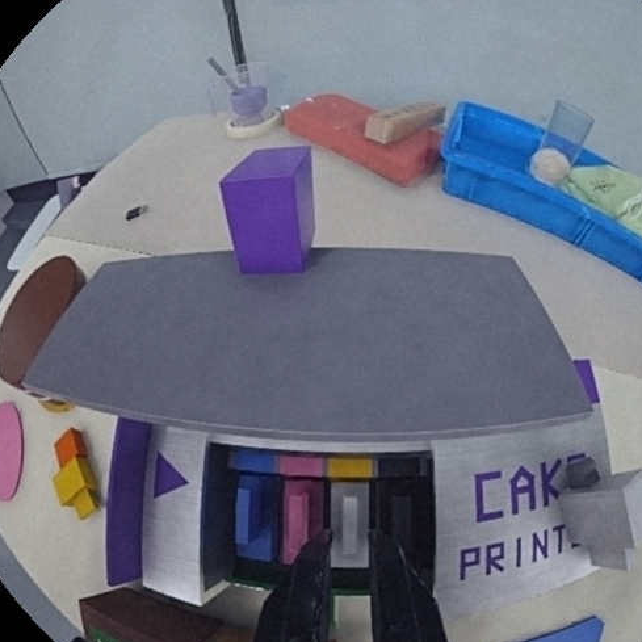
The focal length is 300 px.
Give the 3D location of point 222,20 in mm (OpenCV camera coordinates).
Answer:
(-281, -758, 463)

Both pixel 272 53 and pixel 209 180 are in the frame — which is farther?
pixel 272 53

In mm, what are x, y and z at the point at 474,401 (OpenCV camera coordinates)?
(19, 10, 33)

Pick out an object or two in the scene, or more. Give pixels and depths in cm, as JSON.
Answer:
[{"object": "red block like case", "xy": [332, 117], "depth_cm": 36.4}, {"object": "blue plastic bin", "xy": [486, 142], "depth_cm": 38.8}, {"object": "light grey block", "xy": [592, 513], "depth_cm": 6.6}, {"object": "container", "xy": [247, 97], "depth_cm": 37.4}]

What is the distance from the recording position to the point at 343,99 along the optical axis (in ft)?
1.268

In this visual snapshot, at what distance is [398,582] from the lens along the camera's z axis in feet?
0.175

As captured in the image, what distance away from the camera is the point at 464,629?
11.0 centimetres

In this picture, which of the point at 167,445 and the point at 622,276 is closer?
the point at 167,445

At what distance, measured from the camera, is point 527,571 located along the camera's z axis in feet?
0.248

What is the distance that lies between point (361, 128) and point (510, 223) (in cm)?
22.5

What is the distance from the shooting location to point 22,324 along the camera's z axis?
0.189m

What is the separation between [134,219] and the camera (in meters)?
0.346

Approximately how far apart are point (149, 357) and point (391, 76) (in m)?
0.642

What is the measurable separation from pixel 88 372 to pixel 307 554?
2.89 inches

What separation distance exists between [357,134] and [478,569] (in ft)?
1.377

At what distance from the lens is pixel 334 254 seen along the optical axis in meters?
0.056

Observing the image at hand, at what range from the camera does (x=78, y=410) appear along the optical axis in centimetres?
21.7

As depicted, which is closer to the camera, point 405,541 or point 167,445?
point 405,541
